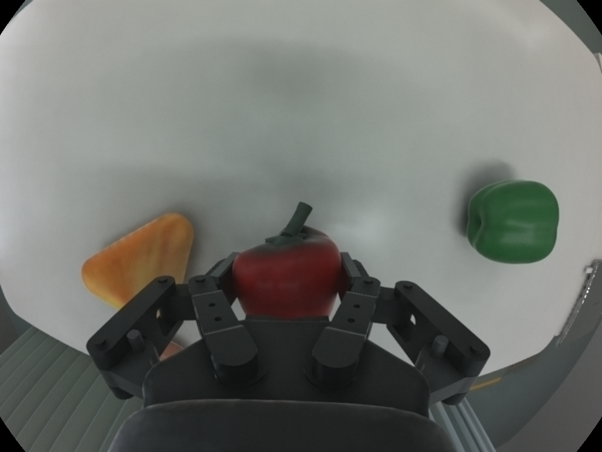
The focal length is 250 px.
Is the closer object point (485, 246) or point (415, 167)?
point (485, 246)

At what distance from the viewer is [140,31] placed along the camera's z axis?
14.4cm

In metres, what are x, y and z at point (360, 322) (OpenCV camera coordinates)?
(0.019, 0.031, 0.073)

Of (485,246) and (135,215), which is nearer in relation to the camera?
(485,246)

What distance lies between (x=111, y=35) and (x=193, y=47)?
0.362 feet

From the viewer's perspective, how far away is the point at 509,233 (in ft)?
0.46

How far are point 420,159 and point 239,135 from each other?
150 mm

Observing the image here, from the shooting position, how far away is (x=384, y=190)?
193 millimetres

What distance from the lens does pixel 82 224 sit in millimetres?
196

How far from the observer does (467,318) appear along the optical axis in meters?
0.24

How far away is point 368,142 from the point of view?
18.2 cm

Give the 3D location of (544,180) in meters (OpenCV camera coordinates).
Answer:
(0.297, -0.056, 0.190)

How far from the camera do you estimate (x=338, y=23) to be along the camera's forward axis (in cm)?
15.3

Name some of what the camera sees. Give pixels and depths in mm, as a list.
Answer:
- green bell pepper [514, 219]: 136 mm
- red bell pepper [274, 273]: 112 mm

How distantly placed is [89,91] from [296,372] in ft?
0.97

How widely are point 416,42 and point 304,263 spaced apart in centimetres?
20.8

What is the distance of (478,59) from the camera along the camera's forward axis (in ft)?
0.51
